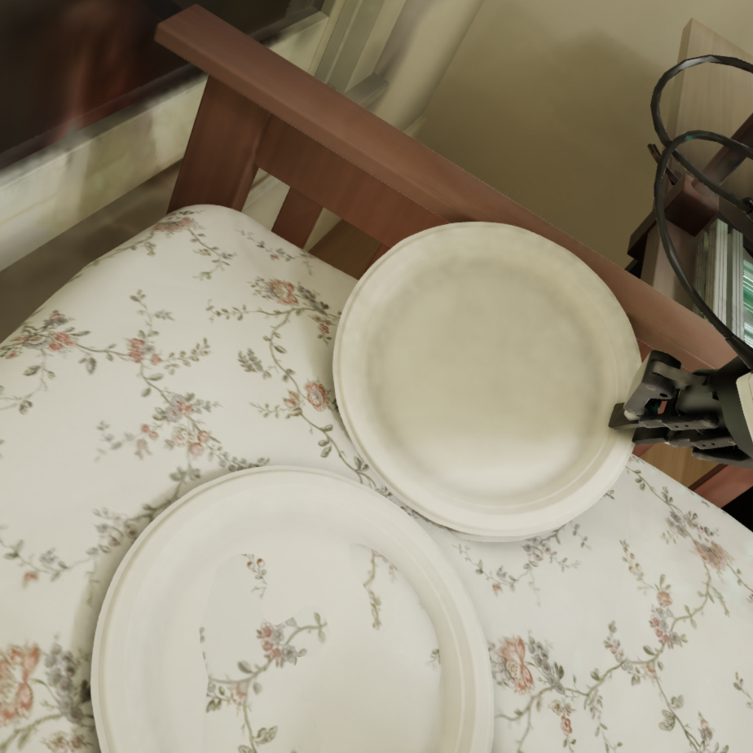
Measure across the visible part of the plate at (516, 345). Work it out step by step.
Physical span ≈ 25.1 cm
Opposite edges: (473, 533), (498, 223)
Apparent span = sqrt((498 - 473)^2 + (533 - 223)^2) = 311 px
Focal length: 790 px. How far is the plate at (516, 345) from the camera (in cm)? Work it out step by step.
Distance = focal length * physical span / apparent span = 790 * 25.1 / 311 = 63.8 cm
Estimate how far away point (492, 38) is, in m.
2.107
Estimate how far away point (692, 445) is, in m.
0.587
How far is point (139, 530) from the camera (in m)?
0.481
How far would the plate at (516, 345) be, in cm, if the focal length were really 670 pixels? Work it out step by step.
Distance = focal length * physical span / apparent span = 670 * 25.1 / 311 = 54.1 cm
